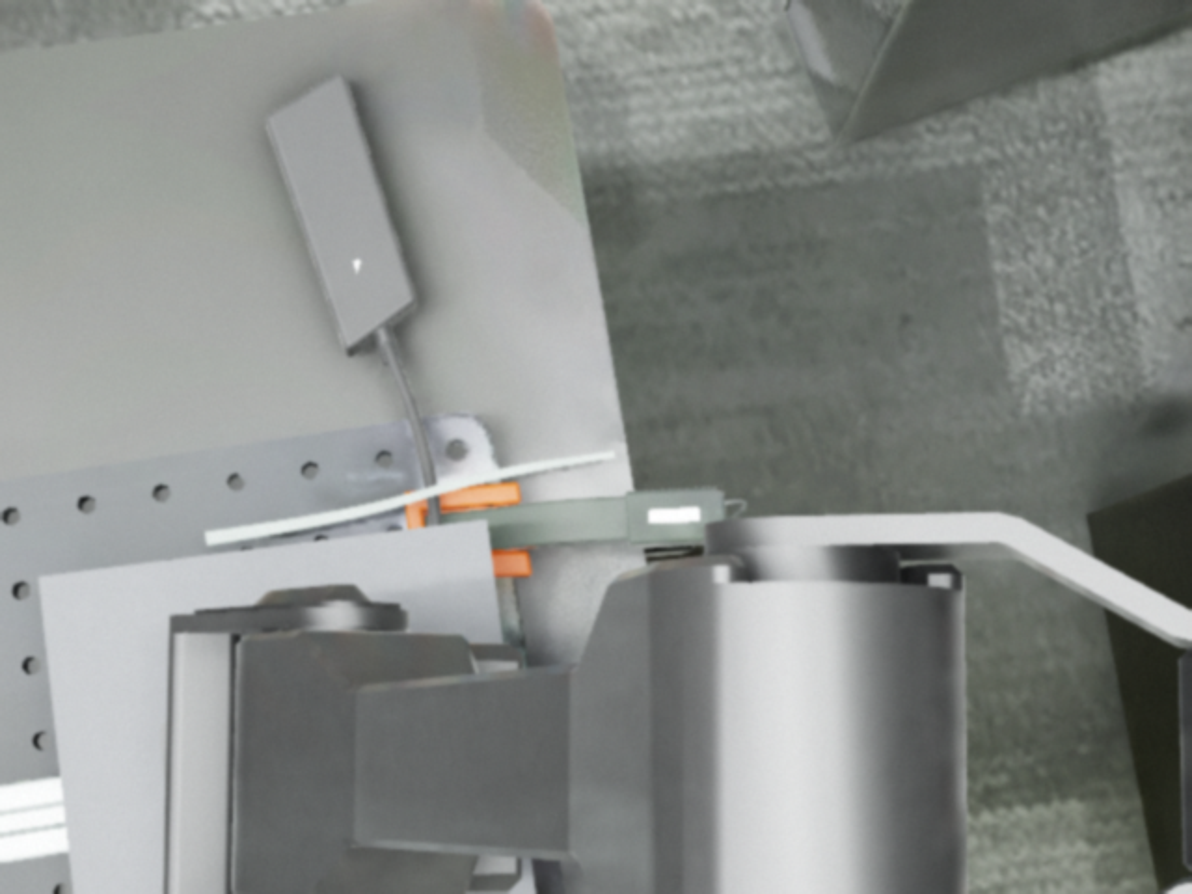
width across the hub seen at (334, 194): 0.030 m
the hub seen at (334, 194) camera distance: 0.923 m
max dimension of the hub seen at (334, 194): 0.086 m
